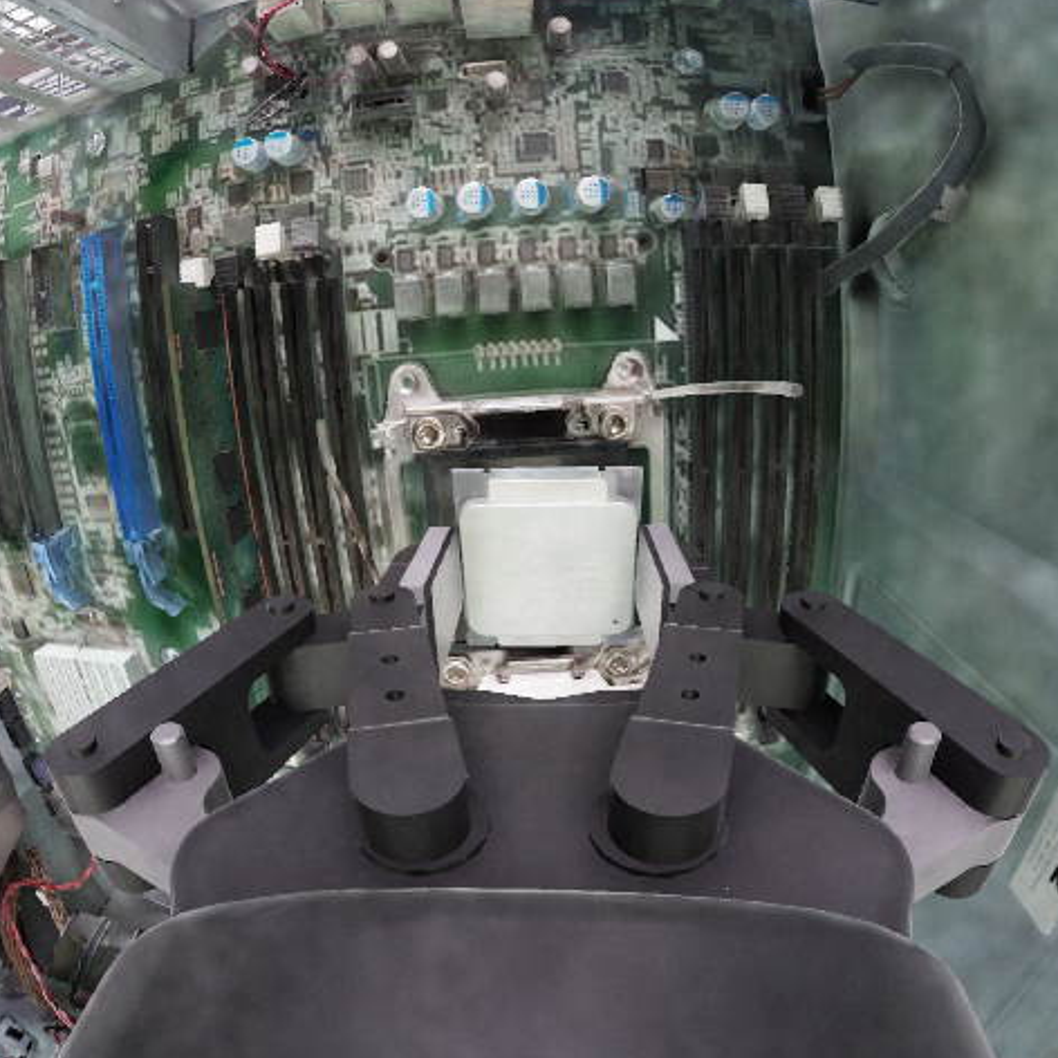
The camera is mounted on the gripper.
- What's the silver cpu at pixel <557, 530>'s width?
- 4.3 centimeters
- What's the depth of the ram stick at pixel <214, 391> in this frame?
- 14.6 centimeters
- Estimate the real-world distance between the ram stick at pixel <214, 391> and the silver cpu at pixel <557, 530>.
- 9.1 centimeters
- At what distance from the camera does the silver cpu at pixel <557, 530> appear?
- 14.8 centimeters
